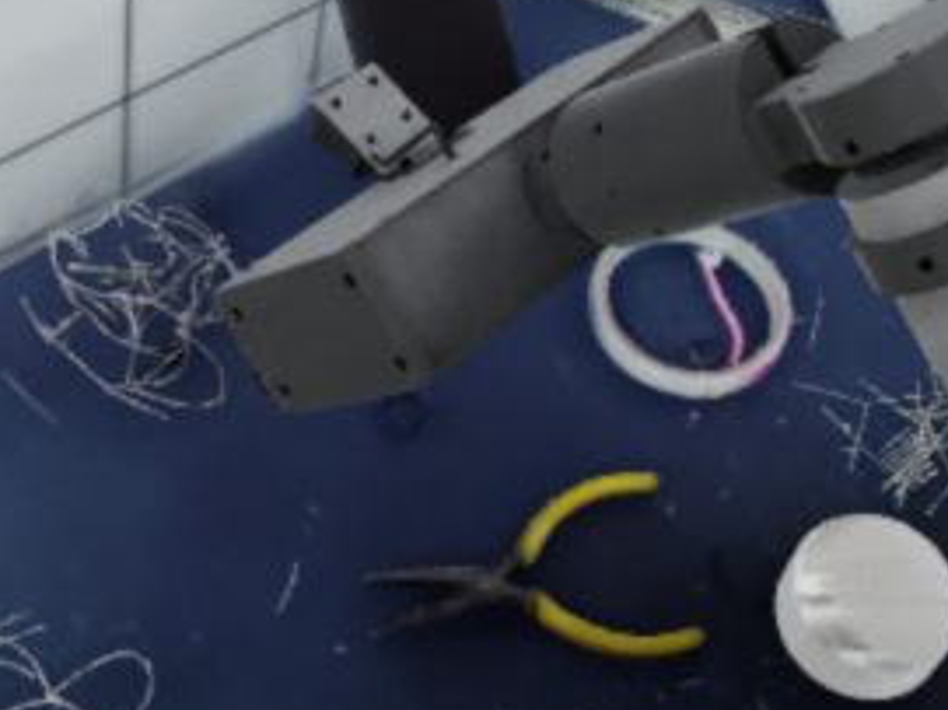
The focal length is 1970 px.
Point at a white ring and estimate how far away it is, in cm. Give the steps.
Location: (732, 250)
Endpoints: (594, 335), (790, 296)
Size in the image = √((790 - 594)² + (335 - 296)²) = 200 px
Actual size ≈ 9.1 cm
Distance = focal length × actual size / size in the image = 1970 × 9.1 / 200 = 89.6 cm
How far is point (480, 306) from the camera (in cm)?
55.1
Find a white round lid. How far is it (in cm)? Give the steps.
Location: (869, 638)
Endpoints: (803, 542), (931, 670)
Size in the image = √((931 - 803)² + (670 - 542)²) = 181 px
Actual size ≈ 7.0 cm
Distance = focal length × actual size / size in the image = 1970 × 7.0 / 181 = 76.2 cm
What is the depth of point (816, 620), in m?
0.759
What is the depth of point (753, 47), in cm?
49.4
